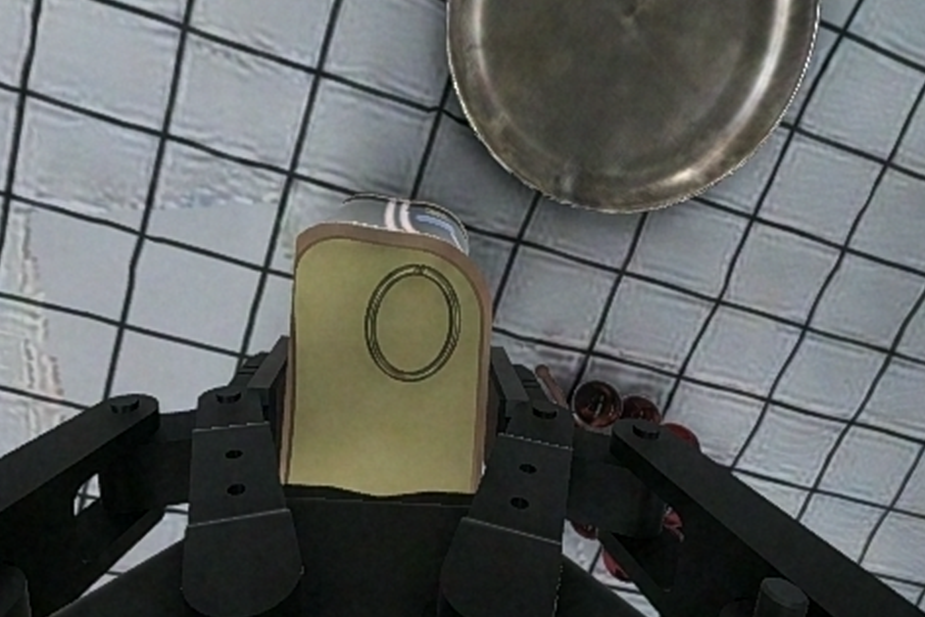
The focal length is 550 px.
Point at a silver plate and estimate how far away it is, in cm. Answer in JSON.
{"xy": [628, 16], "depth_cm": 20.5}
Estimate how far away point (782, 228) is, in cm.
23.6
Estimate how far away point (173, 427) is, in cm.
10.9
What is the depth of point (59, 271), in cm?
20.9
